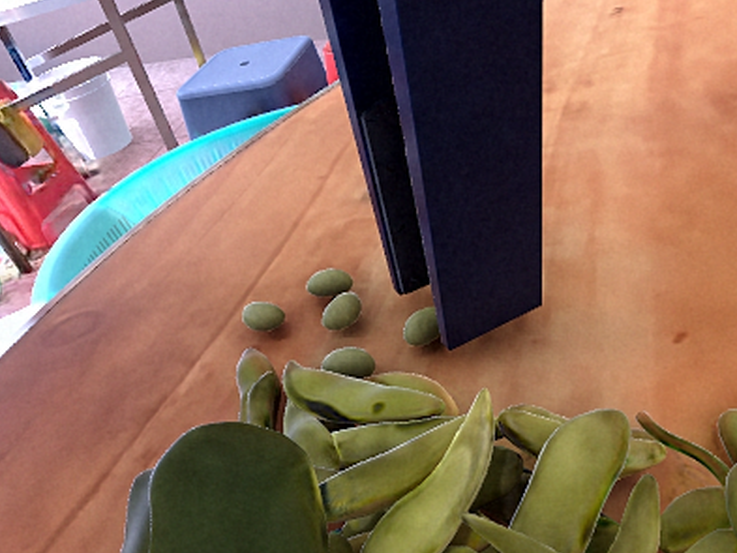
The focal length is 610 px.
what's the gap in depth from the surface at 482,233 to the surface at 154,195
A rough figure will do. Use a full sentence.
How much farther the surface at 154,195 is than the surface at 482,233 from the camera: 21 inches.

How far off is the surface at 636,212 from whoever took this picture? A rough figure will do. Tell me briefly.
The surface at 636,212 is at a depth of 7 inches.

Which object lies further away from the lens, the surface at 484,111 or the surface at 445,522? Use a full sentence.
As for the surface at 484,111 and the surface at 445,522, the farther away is the surface at 484,111.

